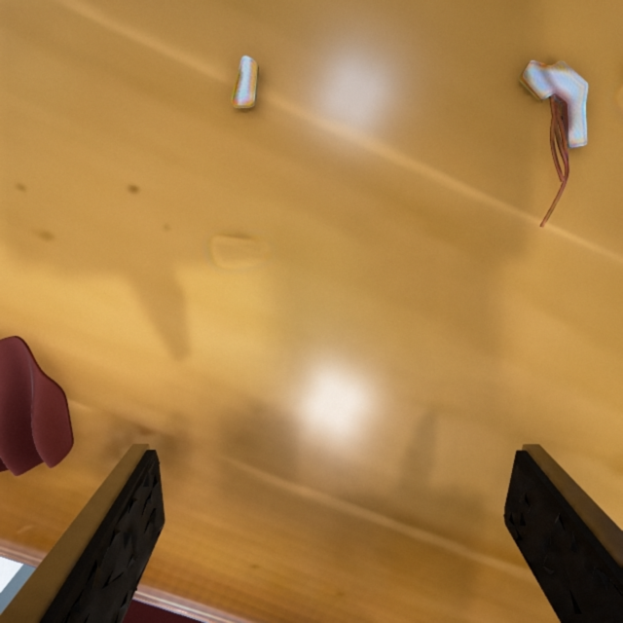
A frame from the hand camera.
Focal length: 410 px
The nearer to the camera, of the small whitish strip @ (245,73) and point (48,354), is the small whitish strip @ (245,73).
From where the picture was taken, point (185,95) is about 13.4 cm away.
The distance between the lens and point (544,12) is 13.1 cm.
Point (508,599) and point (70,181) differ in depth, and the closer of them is point (70,181).
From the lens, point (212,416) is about 15.9 cm away.
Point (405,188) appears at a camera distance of 14.2 cm.
